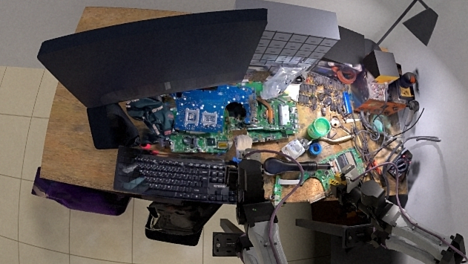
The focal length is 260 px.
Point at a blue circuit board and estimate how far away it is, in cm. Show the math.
Pixel: (200, 107)
Opposite edges: (212, 89), (218, 133)
Size in the image = sqrt((218 - 212)^2 + (133 - 89)^2) = 44 px
Physical size ≈ 14.7 cm
Distance from the camera = focal length * physical size / size in the image = 260 * 14.7 / 44 = 86.9 cm
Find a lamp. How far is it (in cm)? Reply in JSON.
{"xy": [417, 24], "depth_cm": 64.2}
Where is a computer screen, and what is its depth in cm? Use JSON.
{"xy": [168, 65], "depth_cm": 60.4}
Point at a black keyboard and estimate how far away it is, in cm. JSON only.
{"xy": [174, 180], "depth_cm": 73.6}
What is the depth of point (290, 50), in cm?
83.0
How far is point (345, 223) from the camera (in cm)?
117.7
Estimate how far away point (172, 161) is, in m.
0.752
